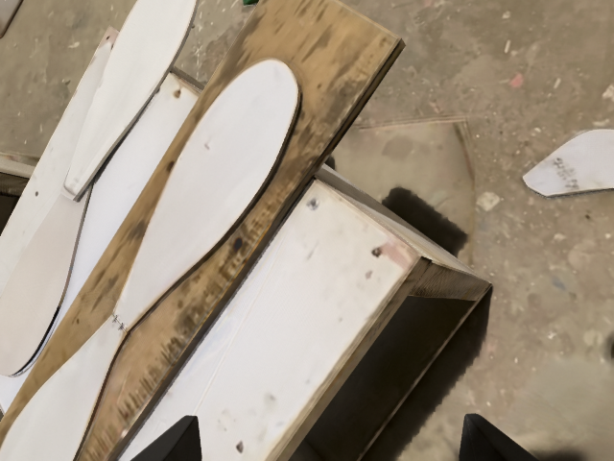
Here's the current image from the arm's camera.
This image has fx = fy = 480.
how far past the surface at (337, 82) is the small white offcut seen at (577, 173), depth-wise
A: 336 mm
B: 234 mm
B: 234 mm
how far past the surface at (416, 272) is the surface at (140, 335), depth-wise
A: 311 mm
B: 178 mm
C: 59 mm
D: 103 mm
C: 59 mm
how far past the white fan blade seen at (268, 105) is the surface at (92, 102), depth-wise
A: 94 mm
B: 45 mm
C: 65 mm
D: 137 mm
A: 94 mm
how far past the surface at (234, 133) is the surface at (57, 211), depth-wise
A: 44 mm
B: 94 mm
B: 94 mm
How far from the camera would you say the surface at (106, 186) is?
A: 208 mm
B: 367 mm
B: 367 mm
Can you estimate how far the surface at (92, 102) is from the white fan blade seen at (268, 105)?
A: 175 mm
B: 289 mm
A: 175 mm
